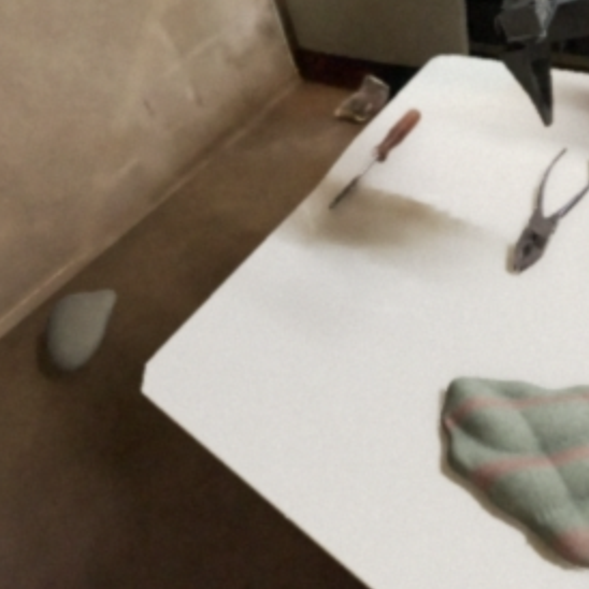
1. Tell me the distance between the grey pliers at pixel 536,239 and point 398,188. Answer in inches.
6.6
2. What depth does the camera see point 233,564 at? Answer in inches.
50.3
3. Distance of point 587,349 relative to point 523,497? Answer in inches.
5.3
